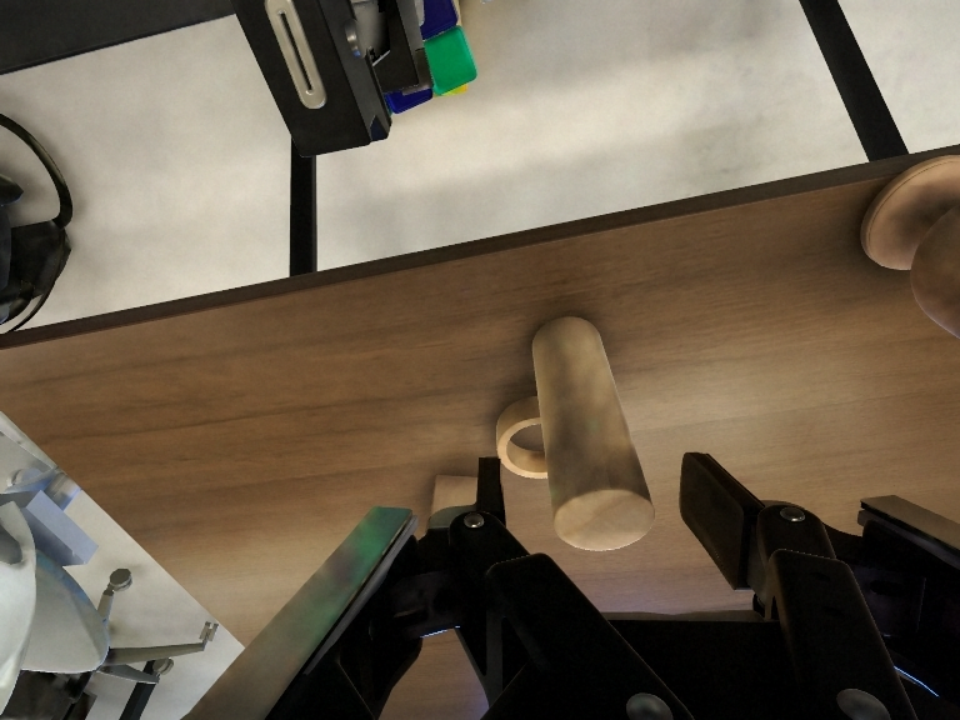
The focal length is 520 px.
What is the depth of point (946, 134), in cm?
82.0
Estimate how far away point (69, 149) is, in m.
0.856
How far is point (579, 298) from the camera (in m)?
0.210
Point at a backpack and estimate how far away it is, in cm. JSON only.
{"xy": [34, 268], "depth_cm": 98.8}
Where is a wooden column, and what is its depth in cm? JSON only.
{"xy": [583, 480], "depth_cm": 14.7}
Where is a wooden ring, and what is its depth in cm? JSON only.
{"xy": [508, 450], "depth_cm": 24.8}
